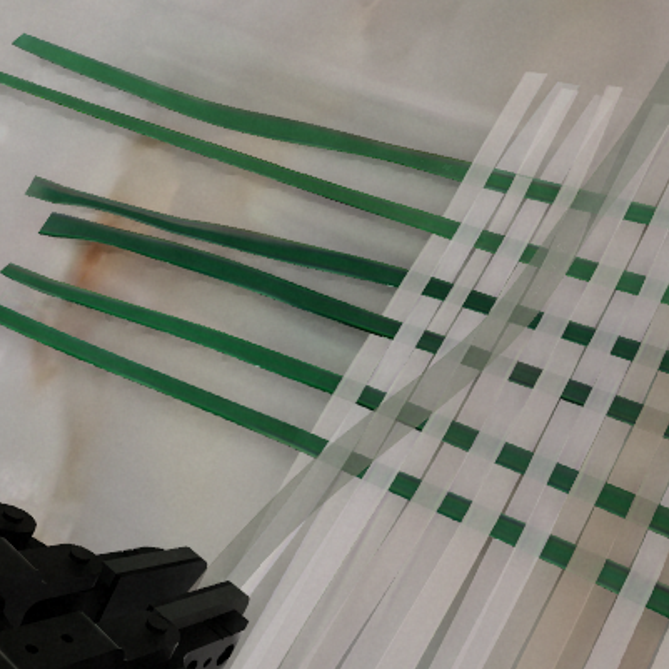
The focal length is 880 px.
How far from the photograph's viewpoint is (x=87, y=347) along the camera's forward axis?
13.89 inches

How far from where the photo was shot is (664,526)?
29.8cm

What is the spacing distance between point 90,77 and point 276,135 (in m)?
0.116

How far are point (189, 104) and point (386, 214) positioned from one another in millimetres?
135

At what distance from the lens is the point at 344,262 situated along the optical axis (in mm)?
378

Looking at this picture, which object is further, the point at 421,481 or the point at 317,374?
the point at 317,374

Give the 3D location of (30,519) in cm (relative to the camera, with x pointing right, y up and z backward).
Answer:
(-7.2, -4.4, -20.0)

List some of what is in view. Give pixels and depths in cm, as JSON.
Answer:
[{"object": "translucent plastic strip", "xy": [429, 396], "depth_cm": 25.8}]

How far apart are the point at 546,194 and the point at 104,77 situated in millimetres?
239

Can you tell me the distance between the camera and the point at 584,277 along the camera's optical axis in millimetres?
355

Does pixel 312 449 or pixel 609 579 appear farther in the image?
pixel 312 449

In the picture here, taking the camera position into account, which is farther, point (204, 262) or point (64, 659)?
point (204, 262)

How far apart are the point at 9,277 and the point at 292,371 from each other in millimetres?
160

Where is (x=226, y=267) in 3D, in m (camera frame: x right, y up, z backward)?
(-0.047, 0.028, -0.382)

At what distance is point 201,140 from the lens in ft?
1.397

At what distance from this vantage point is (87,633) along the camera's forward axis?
0.160 m

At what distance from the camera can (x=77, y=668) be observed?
0.152m

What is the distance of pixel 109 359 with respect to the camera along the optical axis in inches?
13.76
